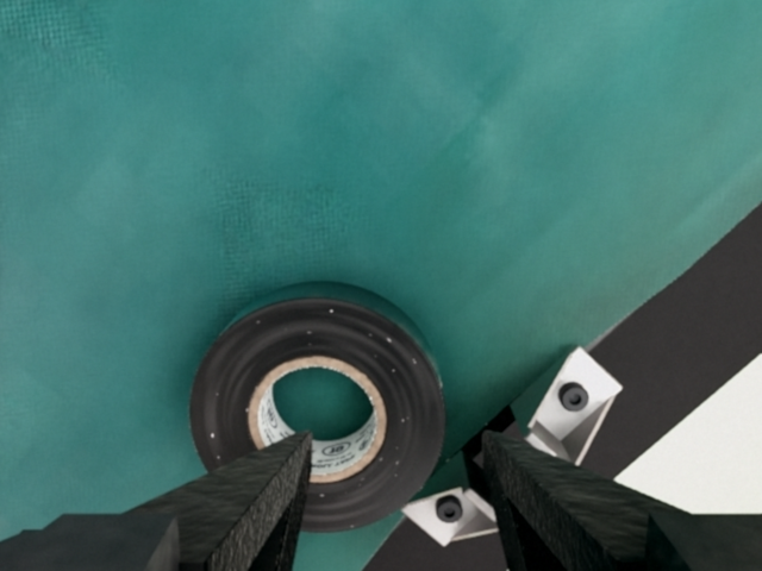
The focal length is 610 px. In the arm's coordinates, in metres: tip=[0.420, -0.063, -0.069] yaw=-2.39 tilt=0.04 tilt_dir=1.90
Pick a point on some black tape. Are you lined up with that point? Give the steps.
Black tape: at (339, 482)
Going straight down, the gripper lands at: (397, 434)
Error right in the image ≈ -0.016 m
Error up in the image ≈ -0.015 m
Image right, in the arm's axes = (cos(yaw), sin(yaw)) = (cos(-2.39), sin(-2.39)) = (-0.731, -0.683)
Image up, in the arm's axes = (-sin(yaw), cos(yaw)) = (0.683, -0.731)
Move = error right × image right + error up × image up = -0.016 × (-0.731, -0.683) + (-0.015) × (0.683, -0.731) = (0.001, 0.022) m
Target = tip + move = (0.420, -0.063) + (0.001, 0.022) = (0.421, -0.041) m
Distance to move = √(0.001² + 0.022²) = 0.022 m
Lined up (within 0.02 m)? 0.022 ≥ 0.02, so no
